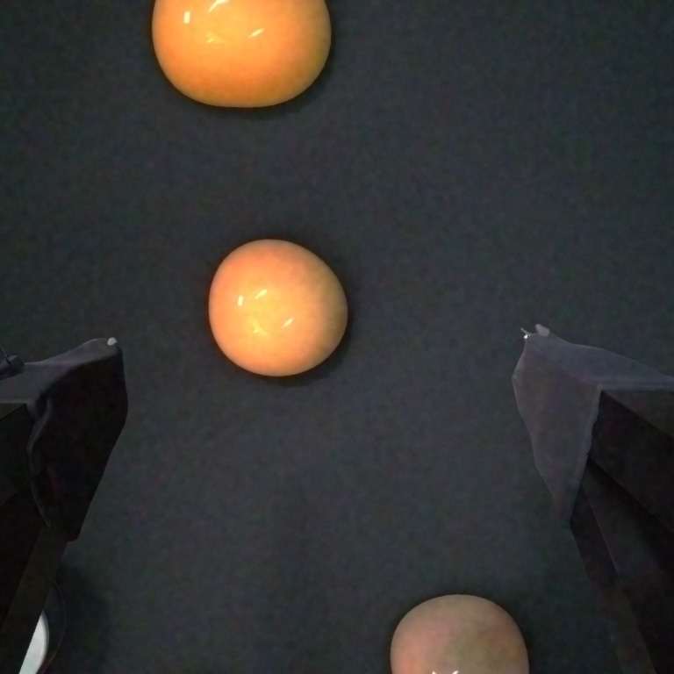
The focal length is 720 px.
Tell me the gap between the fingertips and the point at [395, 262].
approx. 11.1cm
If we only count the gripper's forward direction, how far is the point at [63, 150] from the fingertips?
approx. 11.7cm
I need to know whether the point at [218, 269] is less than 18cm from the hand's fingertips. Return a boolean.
true
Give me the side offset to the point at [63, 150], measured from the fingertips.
7.7cm left
